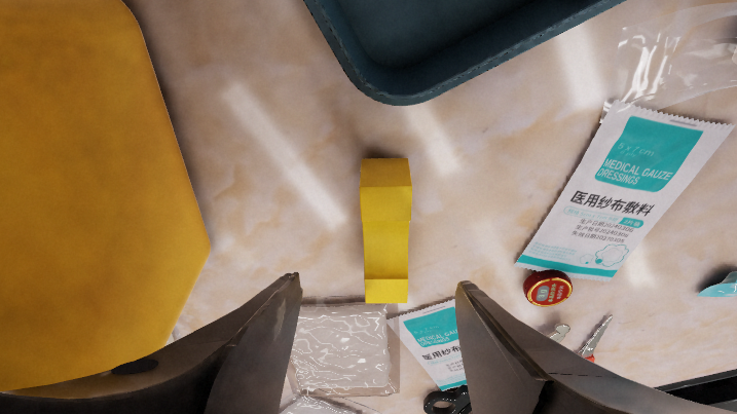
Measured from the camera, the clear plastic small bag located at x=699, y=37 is 5.3 inches away.
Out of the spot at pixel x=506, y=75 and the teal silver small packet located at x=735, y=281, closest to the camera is the spot at pixel x=506, y=75.
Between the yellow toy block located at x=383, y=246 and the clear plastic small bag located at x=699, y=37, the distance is 5.9 inches.
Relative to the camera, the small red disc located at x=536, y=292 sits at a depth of 8.7 inches.
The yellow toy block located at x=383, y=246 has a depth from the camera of 7.5 inches.
